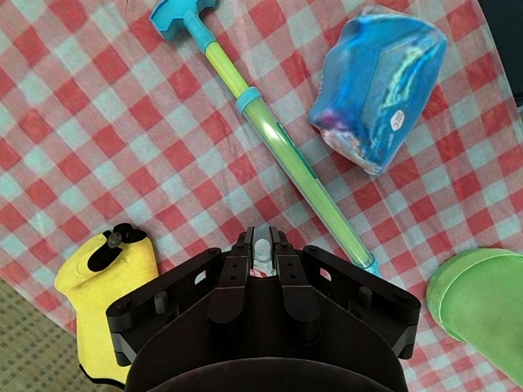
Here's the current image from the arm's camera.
Suppose you drive the end effector forward by 7.1 cm. Would you still come up short of the water pump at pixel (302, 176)? Answer in JSON. -> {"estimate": false}
Should the TCP slide left or right to align with the blue pack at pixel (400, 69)? Answer in JSON. -> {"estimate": "right"}
In the wrist camera image, what side-to-side and up-down translation aligns the tool tip with the water pump in cm? Answer in JSON. Count left and up as positive. -> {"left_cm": -4.7, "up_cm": 5.6}
